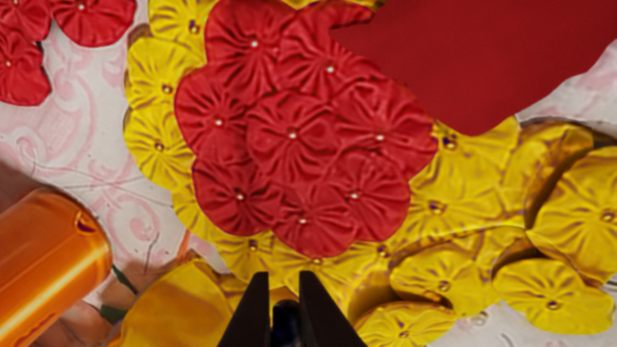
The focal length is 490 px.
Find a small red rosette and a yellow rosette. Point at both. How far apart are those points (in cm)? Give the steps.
Small red rosette: pixel (7, 79), depth: about 31.1 cm
Yellow rosette: pixel (533, 289), depth: about 22.5 cm
Offset across the image: about 30.6 cm
Depth offset = 31.1 - 22.5 = 8.6 cm
Total distance = sqrt(offset across the image^2 + depth offset^2) = sqrt(30.6^2 + 8.6^2) = 31.8 cm
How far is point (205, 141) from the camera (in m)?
0.271
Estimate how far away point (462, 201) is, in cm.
22.8
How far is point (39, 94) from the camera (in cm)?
31.1
